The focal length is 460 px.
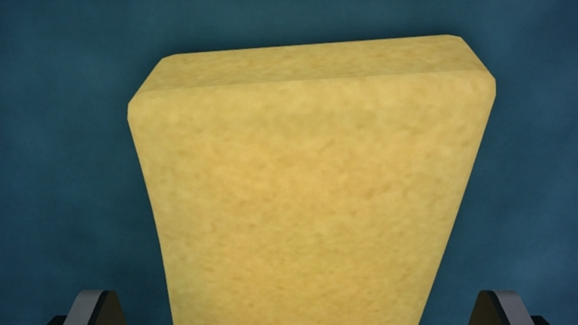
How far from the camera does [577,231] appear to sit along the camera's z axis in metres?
0.149

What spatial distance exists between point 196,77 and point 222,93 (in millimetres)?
10

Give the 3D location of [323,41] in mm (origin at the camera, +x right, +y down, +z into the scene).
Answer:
(9, -30, 114)

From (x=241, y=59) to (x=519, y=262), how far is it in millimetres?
120

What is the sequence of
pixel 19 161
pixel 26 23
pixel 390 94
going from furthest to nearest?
1. pixel 19 161
2. pixel 26 23
3. pixel 390 94

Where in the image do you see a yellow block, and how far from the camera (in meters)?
(323, 166), 0.098 meters

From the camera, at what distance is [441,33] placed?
113 millimetres

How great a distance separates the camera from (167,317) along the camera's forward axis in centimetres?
17.4

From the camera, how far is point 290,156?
97 millimetres

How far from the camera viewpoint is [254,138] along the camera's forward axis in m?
0.094

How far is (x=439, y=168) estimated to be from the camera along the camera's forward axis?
0.098 m

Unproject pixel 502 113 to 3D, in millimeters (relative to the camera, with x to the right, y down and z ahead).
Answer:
(59, -14, 125)

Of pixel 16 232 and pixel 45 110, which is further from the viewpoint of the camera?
pixel 16 232

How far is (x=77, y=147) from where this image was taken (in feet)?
0.431

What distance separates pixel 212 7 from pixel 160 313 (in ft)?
0.388

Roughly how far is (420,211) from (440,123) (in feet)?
0.077

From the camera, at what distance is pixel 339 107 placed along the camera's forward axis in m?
0.090

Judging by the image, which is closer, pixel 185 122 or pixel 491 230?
pixel 185 122
